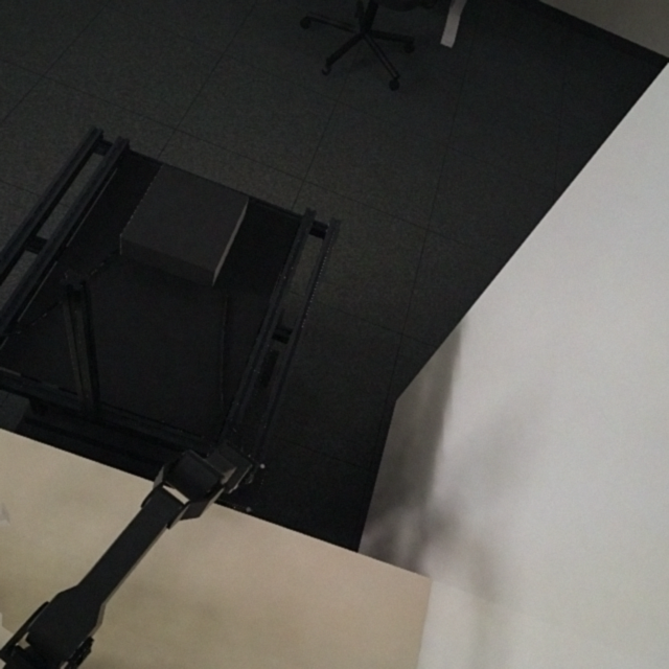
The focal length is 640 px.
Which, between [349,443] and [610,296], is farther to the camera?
[349,443]

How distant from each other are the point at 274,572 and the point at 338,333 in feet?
4.338

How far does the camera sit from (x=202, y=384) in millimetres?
1410

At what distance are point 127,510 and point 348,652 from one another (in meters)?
0.504

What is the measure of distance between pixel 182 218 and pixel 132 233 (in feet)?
0.415

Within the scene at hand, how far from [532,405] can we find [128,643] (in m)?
0.840

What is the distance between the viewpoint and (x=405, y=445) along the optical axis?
1.997m

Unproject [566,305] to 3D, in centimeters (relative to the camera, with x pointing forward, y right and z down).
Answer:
(119.4, 43.5, -5.4)

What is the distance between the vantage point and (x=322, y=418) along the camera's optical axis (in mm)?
2277

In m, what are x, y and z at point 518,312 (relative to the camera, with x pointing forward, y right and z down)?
(1.437, 0.417, -0.051)

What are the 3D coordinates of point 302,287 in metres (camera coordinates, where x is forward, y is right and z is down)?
(2.542, -0.127, -0.186)

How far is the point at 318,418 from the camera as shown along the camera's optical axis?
89.47 inches

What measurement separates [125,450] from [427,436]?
0.847 metres

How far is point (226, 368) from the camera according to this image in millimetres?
1445

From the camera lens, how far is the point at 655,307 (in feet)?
2.917

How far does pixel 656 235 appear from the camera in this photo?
0.963 metres

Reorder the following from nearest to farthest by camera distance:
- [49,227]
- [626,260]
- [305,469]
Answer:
[626,260] < [305,469] < [49,227]

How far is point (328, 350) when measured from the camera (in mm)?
2427

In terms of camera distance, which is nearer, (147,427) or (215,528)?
(215,528)

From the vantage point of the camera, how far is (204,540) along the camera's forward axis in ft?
4.075

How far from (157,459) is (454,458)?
842mm

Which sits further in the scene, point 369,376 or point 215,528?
point 369,376

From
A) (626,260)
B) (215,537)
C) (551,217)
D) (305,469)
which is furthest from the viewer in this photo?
(305,469)
